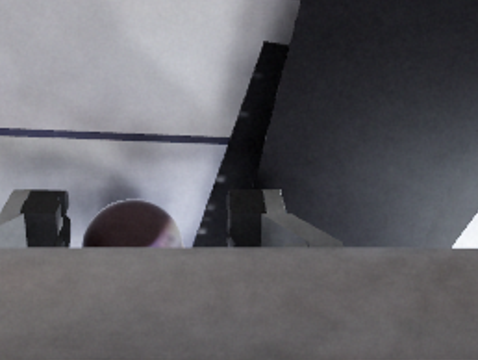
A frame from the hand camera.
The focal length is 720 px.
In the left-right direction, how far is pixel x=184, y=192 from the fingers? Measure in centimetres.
Probably 1.0 cm right.
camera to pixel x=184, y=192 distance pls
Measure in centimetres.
About 21.5 cm.
